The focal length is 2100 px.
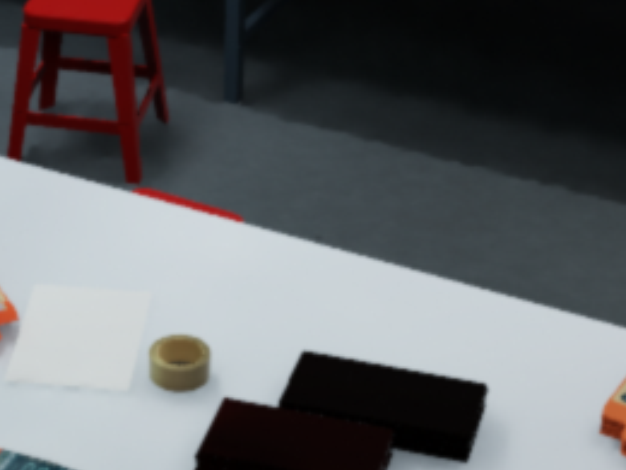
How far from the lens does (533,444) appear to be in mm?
3410

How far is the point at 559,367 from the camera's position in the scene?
141.55 inches

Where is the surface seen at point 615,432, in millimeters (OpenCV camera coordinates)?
(485, 319, 3427)

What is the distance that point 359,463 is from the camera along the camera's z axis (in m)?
3.256

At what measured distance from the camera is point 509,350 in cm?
363.1

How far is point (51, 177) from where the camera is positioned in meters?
4.062

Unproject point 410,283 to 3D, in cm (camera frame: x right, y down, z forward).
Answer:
(17.5, 8.7, 379.7)

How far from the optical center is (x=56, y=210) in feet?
12.981

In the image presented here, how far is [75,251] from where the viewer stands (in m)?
3.838

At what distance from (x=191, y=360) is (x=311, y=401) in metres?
0.267

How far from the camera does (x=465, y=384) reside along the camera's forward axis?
344.7cm

